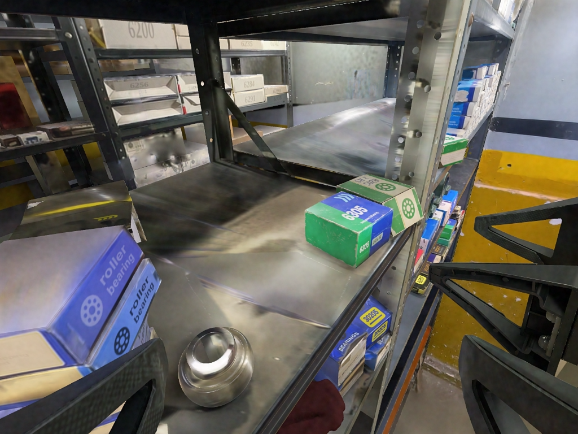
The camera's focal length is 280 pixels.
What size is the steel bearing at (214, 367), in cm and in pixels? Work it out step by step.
True size: about 4.7 cm
Edge pixels: (178, 367), (253, 367)
Apparent size = 253 - 178 = 75 px
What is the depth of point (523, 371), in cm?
6.7
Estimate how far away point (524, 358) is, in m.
0.167
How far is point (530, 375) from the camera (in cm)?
6.5
